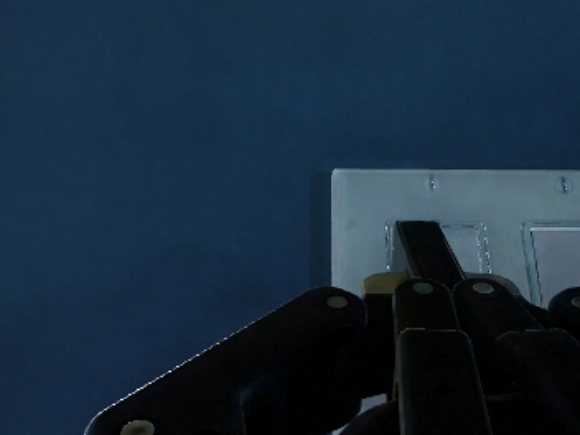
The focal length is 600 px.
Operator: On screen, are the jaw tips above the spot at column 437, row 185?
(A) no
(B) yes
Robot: (A)
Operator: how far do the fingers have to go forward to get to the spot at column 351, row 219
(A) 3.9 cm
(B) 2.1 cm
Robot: (A)
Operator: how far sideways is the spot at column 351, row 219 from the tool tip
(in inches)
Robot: left 0.5 in
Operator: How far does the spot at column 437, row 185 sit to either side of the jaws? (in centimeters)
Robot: right 1.7 cm
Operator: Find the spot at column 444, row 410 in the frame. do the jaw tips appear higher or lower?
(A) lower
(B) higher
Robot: (B)
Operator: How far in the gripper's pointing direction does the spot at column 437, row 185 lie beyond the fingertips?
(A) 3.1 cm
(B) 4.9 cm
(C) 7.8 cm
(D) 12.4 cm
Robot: (B)
